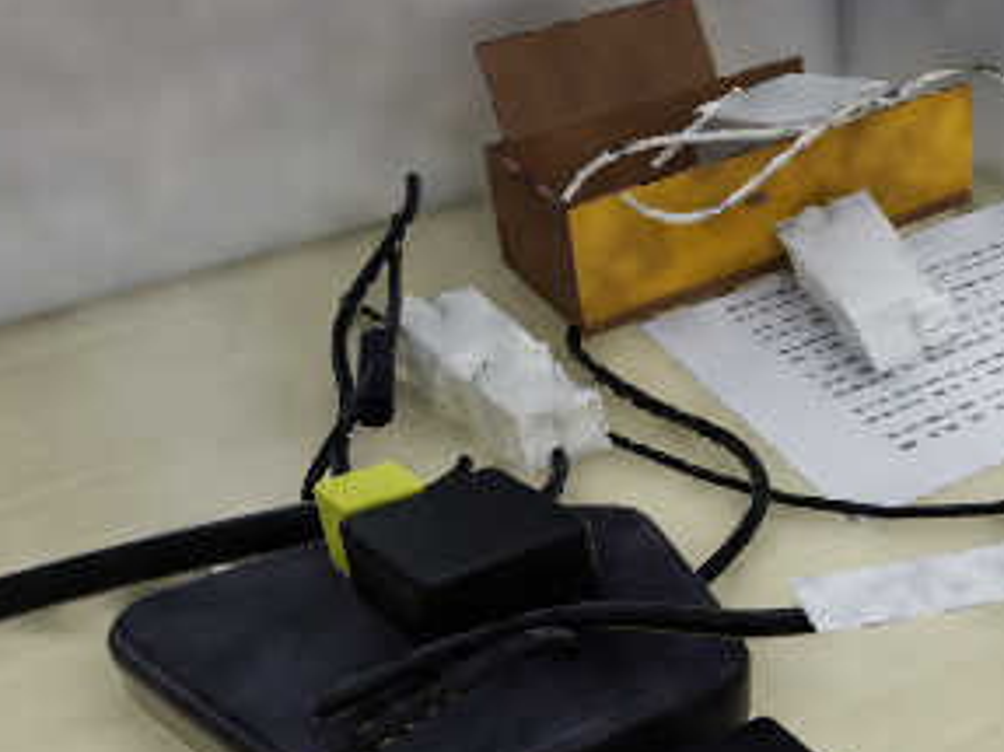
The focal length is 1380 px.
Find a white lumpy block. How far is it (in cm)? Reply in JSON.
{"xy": [453, 348], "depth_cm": 49.1}
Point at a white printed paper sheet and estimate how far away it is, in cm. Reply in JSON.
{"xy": [897, 442], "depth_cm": 45.0}
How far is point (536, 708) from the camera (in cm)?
33.2
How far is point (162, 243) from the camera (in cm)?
62.5
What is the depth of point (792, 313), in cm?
53.4
